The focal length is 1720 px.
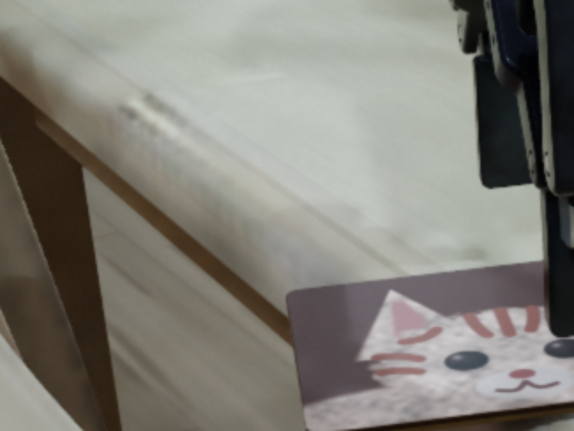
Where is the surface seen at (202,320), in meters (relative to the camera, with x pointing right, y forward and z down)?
(-0.105, 2.153, 0.131)

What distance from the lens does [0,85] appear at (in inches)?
36.93

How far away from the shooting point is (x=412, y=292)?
0.472 metres

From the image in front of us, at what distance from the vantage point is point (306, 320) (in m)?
0.463

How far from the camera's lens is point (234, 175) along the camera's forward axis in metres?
0.577

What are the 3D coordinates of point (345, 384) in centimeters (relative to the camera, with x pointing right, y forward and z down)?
(1.5, 42.9, 4.2)

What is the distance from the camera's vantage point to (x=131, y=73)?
0.681m

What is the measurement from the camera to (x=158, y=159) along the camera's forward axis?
61.6cm

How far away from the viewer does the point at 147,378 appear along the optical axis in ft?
6.654

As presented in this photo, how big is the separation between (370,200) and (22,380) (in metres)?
0.324

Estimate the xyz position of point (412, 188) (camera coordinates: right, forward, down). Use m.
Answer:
(0.040, 0.548, -0.009)

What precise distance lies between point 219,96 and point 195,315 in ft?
5.034

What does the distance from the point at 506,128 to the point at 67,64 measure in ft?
0.926

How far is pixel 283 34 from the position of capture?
710mm

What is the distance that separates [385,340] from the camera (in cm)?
44.9
